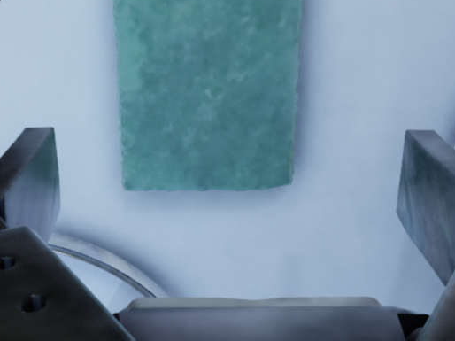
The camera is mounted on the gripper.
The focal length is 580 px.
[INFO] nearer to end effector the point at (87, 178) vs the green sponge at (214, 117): the green sponge
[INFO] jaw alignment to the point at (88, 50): 4.6 centimetres to the left / 1.3 centimetres up
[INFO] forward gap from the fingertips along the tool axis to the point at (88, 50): 7.1 centimetres
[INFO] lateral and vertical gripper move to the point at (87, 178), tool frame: 5.0 centimetres to the left / 3.7 centimetres down
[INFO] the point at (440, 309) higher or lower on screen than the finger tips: lower
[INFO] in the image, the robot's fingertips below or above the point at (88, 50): below
